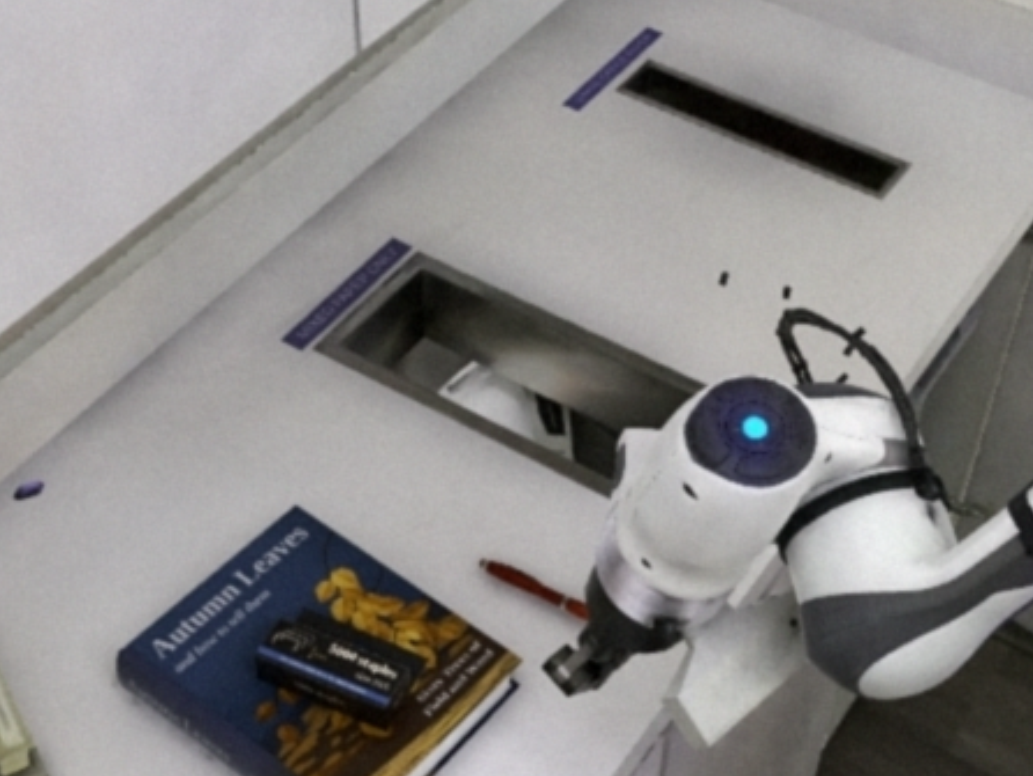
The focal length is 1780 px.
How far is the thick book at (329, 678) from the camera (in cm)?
139.9
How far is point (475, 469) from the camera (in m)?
1.528
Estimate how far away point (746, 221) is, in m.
1.758
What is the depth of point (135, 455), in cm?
153.2
